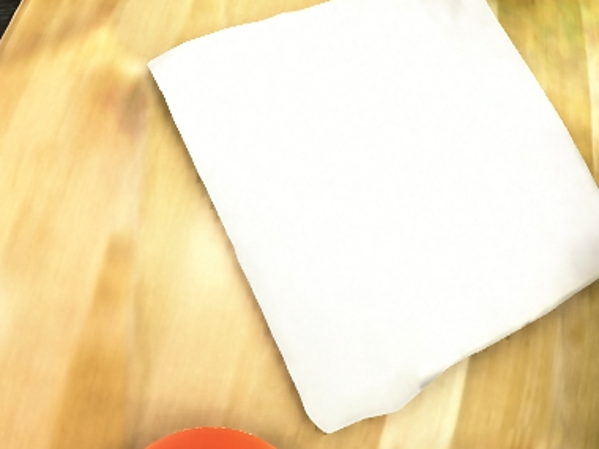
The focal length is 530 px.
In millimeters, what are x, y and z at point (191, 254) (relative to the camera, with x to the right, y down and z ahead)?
(-36, 10, 174)

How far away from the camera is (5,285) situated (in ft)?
0.524

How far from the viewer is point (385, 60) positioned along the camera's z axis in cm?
20.9

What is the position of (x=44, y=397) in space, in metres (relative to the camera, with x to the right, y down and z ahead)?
(-0.082, 0.055, 0.152)

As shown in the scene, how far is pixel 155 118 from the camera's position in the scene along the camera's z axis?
18.7cm

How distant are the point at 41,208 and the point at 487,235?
16.1 cm

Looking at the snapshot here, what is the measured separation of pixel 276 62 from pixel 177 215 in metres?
0.072

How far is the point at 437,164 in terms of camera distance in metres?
0.198

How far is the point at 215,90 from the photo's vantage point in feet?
0.624

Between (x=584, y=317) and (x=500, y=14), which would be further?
(x=500, y=14)

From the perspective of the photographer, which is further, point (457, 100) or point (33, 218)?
point (457, 100)

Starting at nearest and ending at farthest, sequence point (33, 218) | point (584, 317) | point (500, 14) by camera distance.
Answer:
point (33, 218) → point (584, 317) → point (500, 14)

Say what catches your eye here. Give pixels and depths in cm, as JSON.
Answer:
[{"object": "white paper napkin", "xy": [352, 248], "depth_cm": 18.2}]

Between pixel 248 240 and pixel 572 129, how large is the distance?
15.9 cm

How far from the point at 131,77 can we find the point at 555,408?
20.5 centimetres

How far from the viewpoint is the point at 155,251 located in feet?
0.566

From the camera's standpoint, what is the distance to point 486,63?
8.65 inches

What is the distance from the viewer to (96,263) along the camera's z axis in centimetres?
16.8
